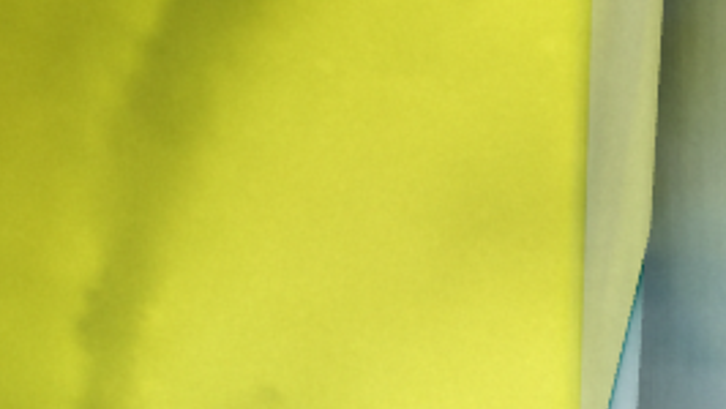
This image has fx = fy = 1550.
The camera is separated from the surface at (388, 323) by 62 mm.
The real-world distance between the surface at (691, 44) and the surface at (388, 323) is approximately 31 mm.
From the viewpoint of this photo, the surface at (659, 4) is 80 mm away.
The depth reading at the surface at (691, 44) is 85 mm.
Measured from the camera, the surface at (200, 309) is 64 mm away.
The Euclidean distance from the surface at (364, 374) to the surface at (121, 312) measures 10 mm.
